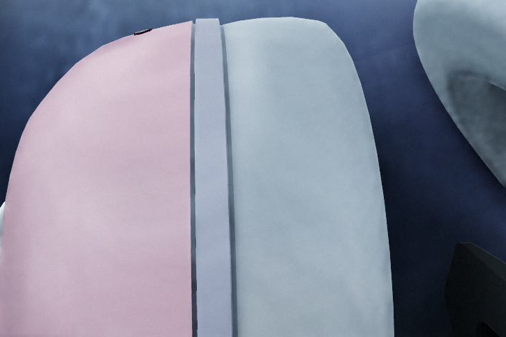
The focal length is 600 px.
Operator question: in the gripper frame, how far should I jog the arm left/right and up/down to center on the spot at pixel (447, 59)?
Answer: 4.4 centimetres to the right, then 3.7 centimetres up.
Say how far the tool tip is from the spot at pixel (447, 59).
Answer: ~6.1 centimetres.
